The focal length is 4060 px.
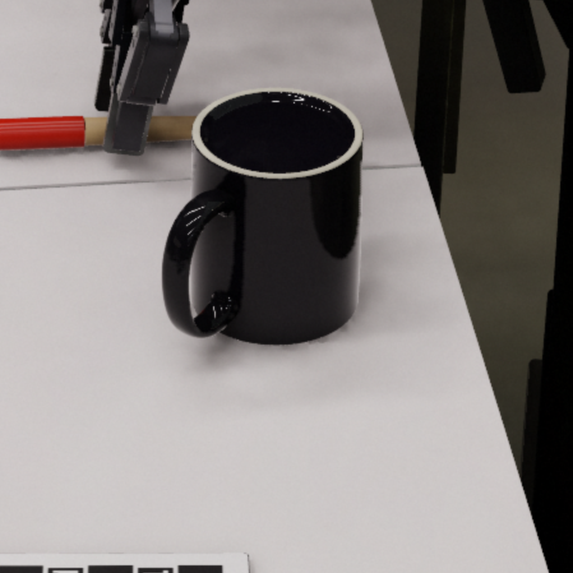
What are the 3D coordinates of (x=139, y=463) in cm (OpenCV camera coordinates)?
(-6.8, 8.2, 187.4)

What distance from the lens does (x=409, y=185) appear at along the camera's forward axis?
81.68 inches

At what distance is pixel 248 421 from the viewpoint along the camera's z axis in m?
1.903

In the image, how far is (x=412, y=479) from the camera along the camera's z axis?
1.868 m

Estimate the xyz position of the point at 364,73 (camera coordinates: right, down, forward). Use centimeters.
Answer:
(4.2, -11.4, 216.6)

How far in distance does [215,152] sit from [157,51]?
0.100 m

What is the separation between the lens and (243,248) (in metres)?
1.924

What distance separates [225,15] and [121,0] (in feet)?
0.614

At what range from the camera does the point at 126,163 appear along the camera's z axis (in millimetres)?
2087

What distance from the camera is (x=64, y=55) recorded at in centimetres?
217.5

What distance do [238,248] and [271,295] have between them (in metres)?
0.029

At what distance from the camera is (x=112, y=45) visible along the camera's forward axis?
6.871 feet

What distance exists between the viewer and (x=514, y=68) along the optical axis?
7.885 ft

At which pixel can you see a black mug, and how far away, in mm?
[289, 266], 1927 mm
